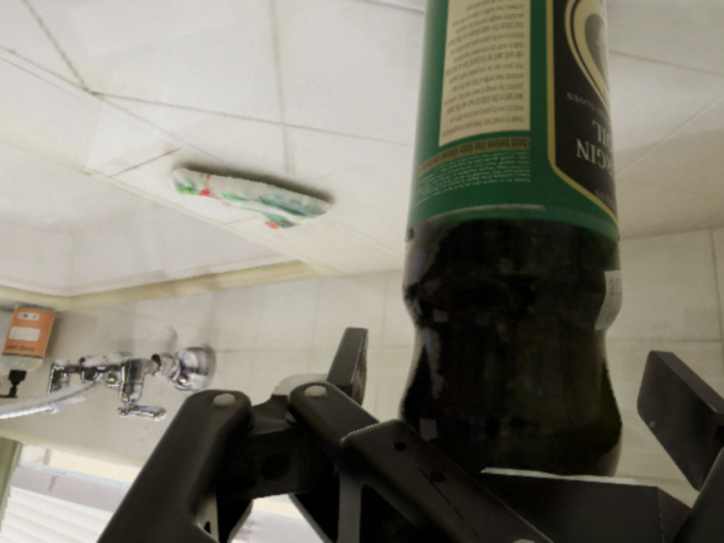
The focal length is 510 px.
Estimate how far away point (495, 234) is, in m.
0.129
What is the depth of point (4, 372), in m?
1.071
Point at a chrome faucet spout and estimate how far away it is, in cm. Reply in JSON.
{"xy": [64, 396], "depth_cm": 68.4}
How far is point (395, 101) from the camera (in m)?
0.275
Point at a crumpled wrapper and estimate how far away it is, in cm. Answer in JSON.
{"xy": [290, 214], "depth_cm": 39.6}
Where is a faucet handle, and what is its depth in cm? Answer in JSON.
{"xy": [157, 410], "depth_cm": 63.3}
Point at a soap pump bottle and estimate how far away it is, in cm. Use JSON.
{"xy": [16, 350], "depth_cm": 97.8}
